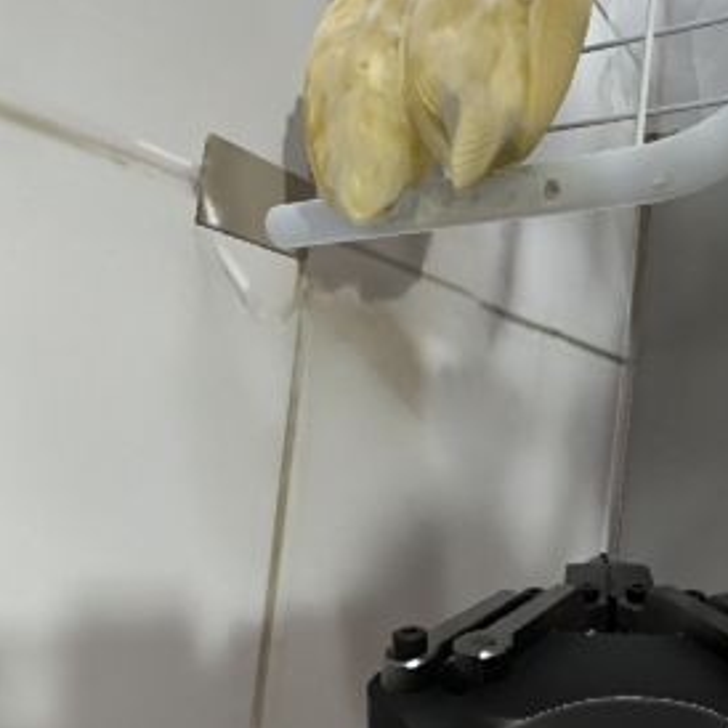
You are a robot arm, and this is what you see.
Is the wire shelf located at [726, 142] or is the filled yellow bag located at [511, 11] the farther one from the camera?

filled yellow bag

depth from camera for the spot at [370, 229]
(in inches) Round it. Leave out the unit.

13

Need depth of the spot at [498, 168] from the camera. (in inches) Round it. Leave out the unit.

11

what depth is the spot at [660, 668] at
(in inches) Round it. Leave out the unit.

4

